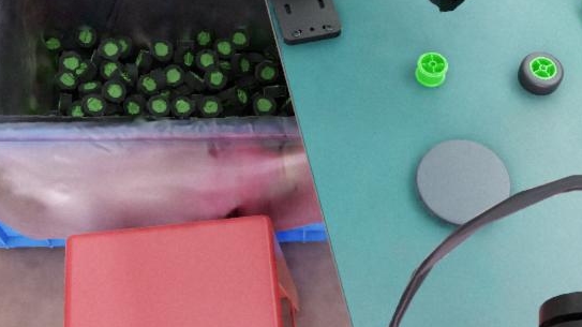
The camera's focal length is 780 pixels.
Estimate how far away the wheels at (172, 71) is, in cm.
158.5
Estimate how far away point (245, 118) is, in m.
1.17
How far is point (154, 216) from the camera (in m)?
1.19
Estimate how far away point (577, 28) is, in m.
0.95
